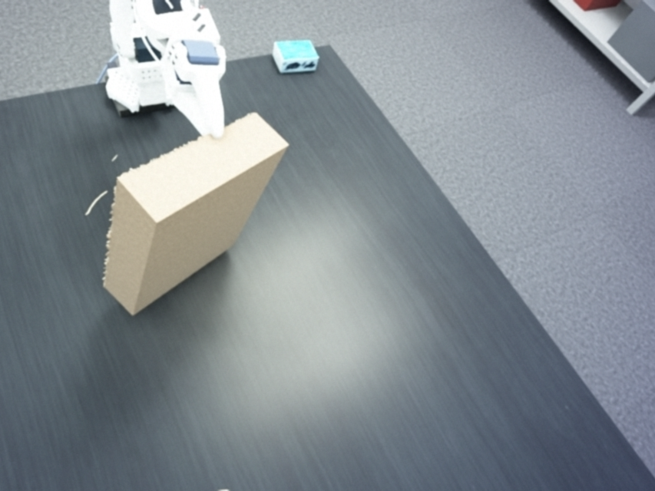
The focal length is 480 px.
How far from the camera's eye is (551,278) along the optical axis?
1.39 metres

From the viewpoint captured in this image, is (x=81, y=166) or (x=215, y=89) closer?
(x=215, y=89)

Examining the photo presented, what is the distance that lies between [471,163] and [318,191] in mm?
934

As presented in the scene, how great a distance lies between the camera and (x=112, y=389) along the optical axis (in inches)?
21.94

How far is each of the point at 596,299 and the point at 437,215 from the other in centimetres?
85.7

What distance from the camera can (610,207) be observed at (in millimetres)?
1601

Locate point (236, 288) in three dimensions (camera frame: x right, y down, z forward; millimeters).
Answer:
(-125, 60, 657)

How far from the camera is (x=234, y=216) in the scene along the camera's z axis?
557mm

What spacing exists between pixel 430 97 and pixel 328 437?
1376mm

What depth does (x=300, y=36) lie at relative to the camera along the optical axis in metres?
1.68

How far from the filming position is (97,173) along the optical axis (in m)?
0.70

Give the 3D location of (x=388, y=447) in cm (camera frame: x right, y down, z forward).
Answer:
(7.6, 25.4, 59.6)

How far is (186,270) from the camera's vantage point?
589 millimetres

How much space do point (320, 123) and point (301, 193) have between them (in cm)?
16.4

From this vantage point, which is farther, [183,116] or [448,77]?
[448,77]

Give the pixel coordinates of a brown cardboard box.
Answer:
(178, 210)

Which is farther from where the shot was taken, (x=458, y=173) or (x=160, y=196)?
(x=458, y=173)

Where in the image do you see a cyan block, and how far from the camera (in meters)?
[300,56], 0.886 meters

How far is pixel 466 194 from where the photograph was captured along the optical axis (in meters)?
1.48
